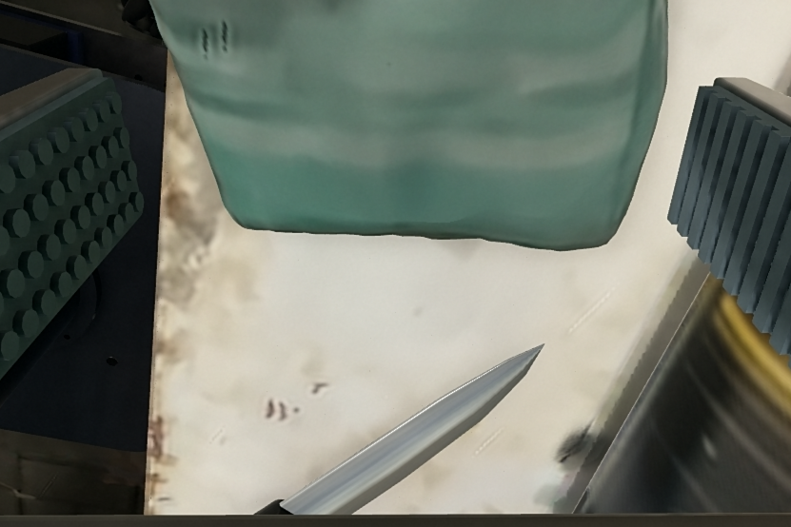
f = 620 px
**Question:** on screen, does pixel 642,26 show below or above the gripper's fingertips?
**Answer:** In the picture, pixel 642,26 is above the gripper's fingertips.

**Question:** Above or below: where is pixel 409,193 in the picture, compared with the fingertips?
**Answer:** In the picture, pixel 409,193 is below the fingertips.

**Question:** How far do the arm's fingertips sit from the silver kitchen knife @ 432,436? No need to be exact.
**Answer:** 21 cm, roughly.

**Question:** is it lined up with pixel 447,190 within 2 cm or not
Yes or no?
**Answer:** No

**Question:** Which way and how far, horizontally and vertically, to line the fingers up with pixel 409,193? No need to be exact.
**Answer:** Slide 0 cm to the left and 5 cm down.

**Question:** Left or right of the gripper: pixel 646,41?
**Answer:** It's right for pixel 646,41.

